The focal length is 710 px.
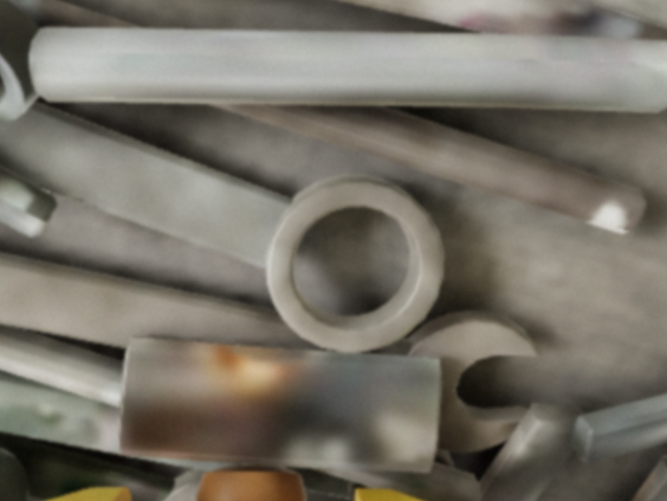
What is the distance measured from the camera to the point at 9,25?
0.073 m

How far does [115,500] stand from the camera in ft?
0.300

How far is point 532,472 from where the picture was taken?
0.110 m

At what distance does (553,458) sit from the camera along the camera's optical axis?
10.9 centimetres

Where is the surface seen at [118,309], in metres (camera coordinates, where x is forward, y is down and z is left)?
(0.097, 0.008, 0.030)

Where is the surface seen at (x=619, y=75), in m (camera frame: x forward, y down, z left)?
(0.078, -0.019, -0.031)

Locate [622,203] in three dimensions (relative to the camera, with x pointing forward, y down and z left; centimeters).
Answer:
(9.3, -0.6, -3.7)

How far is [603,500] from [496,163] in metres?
0.069

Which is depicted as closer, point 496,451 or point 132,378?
point 132,378

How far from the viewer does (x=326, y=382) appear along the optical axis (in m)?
0.098

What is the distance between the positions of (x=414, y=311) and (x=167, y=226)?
0.035 metres

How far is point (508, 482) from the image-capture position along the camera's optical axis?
11.0 centimetres

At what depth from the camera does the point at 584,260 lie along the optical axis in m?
0.104

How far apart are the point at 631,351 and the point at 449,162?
0.047 metres

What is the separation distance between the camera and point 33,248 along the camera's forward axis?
101 mm

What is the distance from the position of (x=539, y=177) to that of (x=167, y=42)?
0.048 meters

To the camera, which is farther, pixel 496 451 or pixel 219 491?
pixel 496 451

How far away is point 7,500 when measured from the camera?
10.3 cm

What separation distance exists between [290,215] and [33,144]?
0.033 m

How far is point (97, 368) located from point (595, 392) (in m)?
0.076
